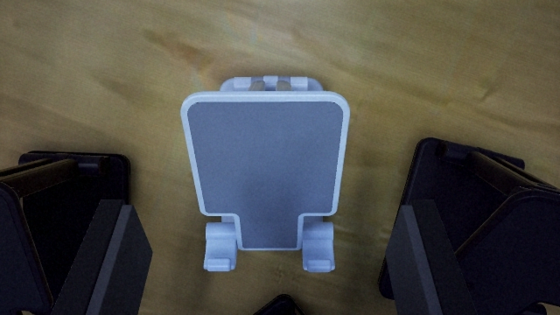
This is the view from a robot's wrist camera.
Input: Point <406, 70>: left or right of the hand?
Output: right
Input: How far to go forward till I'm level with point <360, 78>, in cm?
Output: around 14.8 cm
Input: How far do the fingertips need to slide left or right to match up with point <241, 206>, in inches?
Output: 0.5 in left
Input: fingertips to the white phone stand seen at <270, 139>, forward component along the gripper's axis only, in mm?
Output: around 45 mm
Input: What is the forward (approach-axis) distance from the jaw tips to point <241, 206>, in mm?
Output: around 42 mm
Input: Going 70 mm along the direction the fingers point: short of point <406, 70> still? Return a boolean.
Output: true
